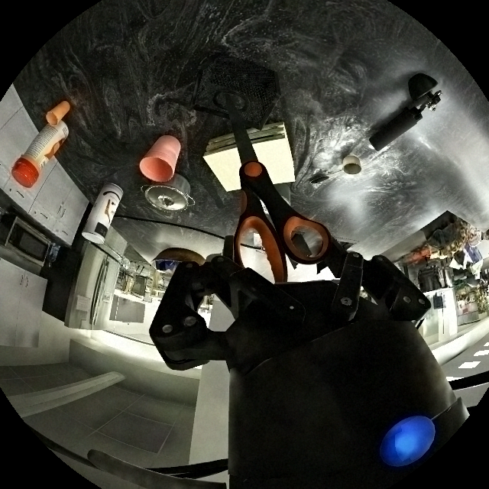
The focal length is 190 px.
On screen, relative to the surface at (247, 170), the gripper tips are lower.
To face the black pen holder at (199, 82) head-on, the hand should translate 3 inches left and 6 inches up.
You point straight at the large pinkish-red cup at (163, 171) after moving 8 inches left and 2 inches up.
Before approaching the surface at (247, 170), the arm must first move 1 inch left and 2 inches up.
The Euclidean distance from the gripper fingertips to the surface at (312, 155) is 12 inches.
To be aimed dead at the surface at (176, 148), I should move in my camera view up.
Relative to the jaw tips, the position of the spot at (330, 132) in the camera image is higher.
